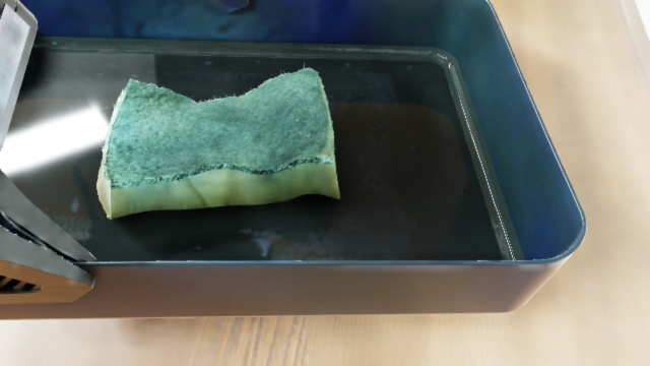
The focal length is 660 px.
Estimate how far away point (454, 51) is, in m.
0.363
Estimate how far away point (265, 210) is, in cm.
28.3
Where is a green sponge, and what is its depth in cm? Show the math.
Pixel: (285, 157)
Opposite edges: (102, 149), (333, 130)
Size in pixels = sqrt((333 - 102)^2 + (149 - 130)^2) = 232 px
Real size ≈ 9.6 cm
Distance from the camera = focal length * real size / size in pixels = 660 * 9.6 / 232 = 27.3 cm
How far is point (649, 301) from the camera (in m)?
0.312
